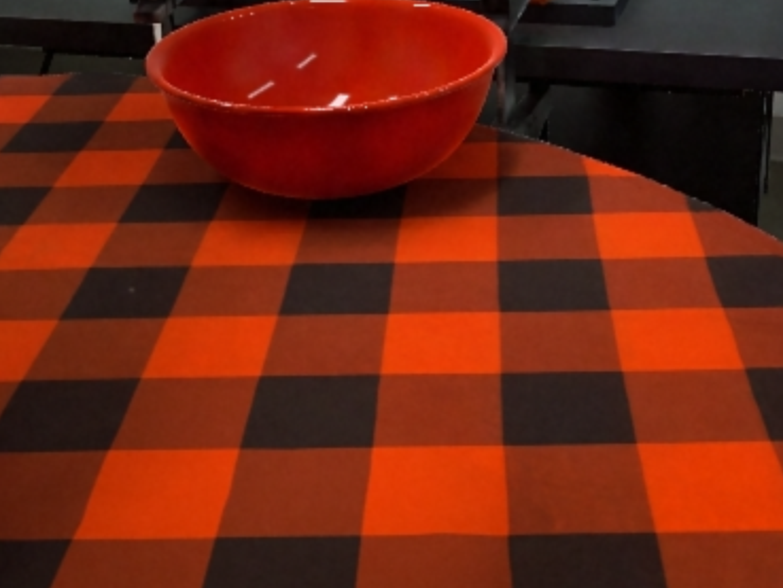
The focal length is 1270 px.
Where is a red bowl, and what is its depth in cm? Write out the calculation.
Location: (293, 130)
Opposite edges: (163, 97), (485, 97)
Size in the image = 485 − 163 = 322 px
Real size ≈ 13.7 cm
Depth = focal length × real size ÷ size in the image = 1270 × 13.7 ÷ 322 = 54.0 cm
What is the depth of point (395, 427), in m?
0.396
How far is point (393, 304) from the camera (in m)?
0.468
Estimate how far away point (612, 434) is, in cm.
39.0
